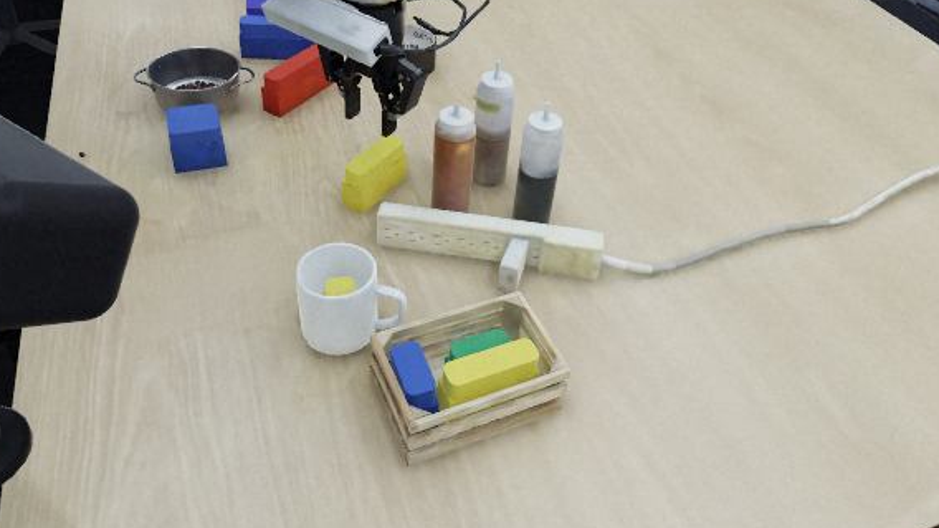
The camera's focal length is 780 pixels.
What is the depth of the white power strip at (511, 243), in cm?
89.7
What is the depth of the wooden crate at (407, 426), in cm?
73.7
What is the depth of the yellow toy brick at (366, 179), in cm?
97.5
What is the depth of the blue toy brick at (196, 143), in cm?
98.4
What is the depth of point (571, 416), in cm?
76.5
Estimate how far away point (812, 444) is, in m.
0.77
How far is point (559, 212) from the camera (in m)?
1.01
